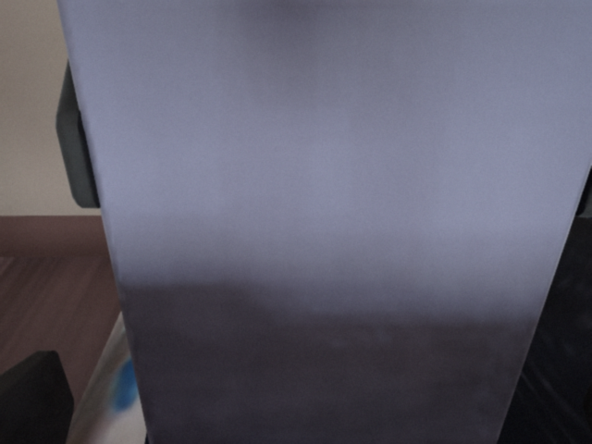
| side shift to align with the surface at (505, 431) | 9 cm right |
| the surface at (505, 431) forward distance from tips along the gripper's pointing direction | 9 cm |
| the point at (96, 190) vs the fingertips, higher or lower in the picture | higher |
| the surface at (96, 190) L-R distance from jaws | 4 cm left |
